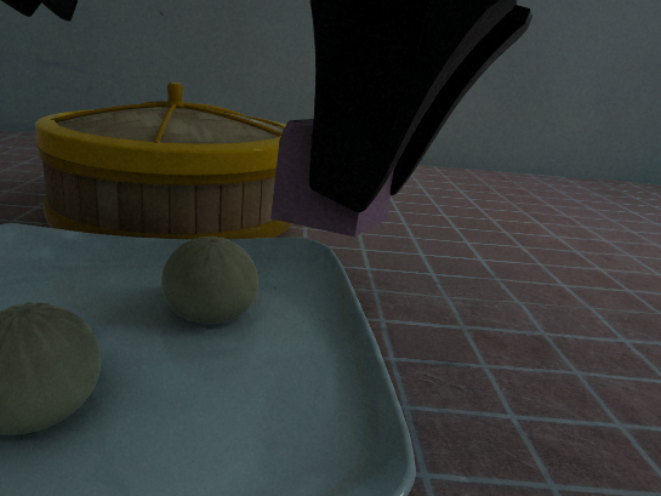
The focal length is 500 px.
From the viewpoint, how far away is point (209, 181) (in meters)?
0.354

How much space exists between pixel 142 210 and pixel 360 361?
20.5 centimetres

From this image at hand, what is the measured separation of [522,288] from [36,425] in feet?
1.045

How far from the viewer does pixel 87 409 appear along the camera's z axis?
0.622 feet

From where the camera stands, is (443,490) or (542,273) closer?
(443,490)

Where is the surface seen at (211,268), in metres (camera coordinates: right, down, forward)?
(-0.060, 0.010, 0.247)

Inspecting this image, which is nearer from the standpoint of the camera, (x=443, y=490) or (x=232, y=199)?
(x=443, y=490)

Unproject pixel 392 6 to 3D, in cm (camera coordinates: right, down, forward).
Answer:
(1.7, -6.7, 14.5)

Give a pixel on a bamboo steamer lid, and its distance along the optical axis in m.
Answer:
(104, 135), 0.352 m

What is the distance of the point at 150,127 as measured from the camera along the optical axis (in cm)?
36.8

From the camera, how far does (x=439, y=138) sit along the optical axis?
0.781 m

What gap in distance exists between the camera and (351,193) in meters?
0.164

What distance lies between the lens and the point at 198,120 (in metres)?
0.397

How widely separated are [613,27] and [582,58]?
2.00 inches

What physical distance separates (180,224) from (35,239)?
9.5 cm

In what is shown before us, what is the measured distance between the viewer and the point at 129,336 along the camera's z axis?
242 mm

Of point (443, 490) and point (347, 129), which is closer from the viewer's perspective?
point (347, 129)

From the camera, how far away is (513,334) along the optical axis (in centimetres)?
30.7
